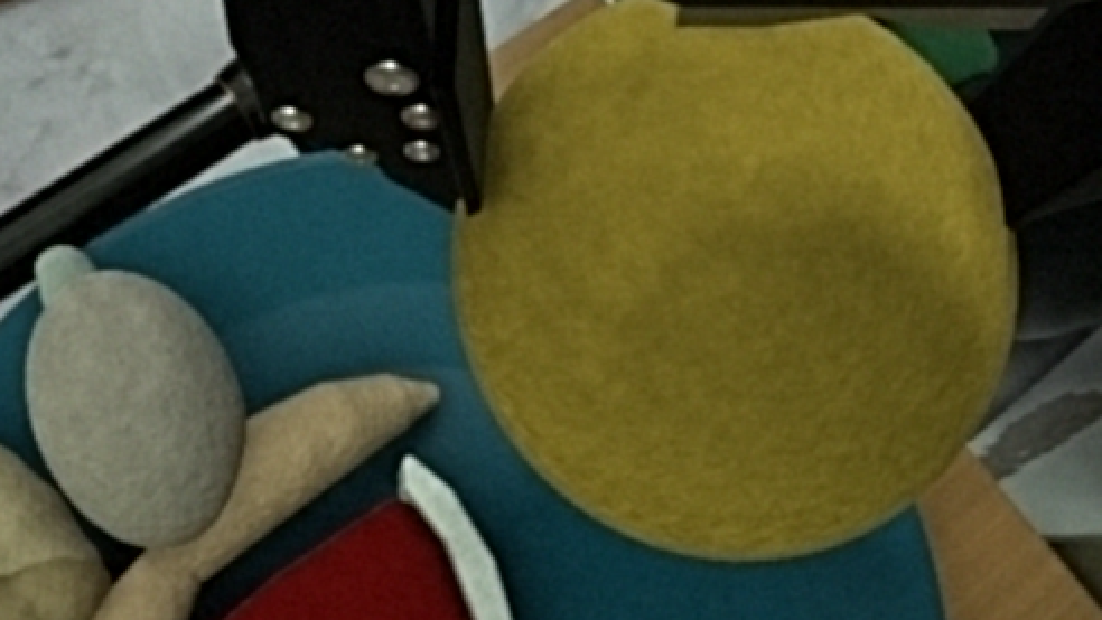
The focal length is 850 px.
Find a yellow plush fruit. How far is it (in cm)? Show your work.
Position in the image: (717, 339)
Opposite edges: (452, 239), (1014, 317)
Apparent size = sqrt((1014 - 452)**2 + (317 - 239)**2) = 567 px
Physical size ~ 7.9 cm
Distance from the camera = focal length * physical size / apparent size = 850 * 7.9 / 567 = 11.8 cm
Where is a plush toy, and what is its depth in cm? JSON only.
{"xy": [169, 477], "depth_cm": 16.9}
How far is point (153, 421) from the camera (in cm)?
16.6
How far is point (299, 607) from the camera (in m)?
0.183
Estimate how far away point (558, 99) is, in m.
0.119
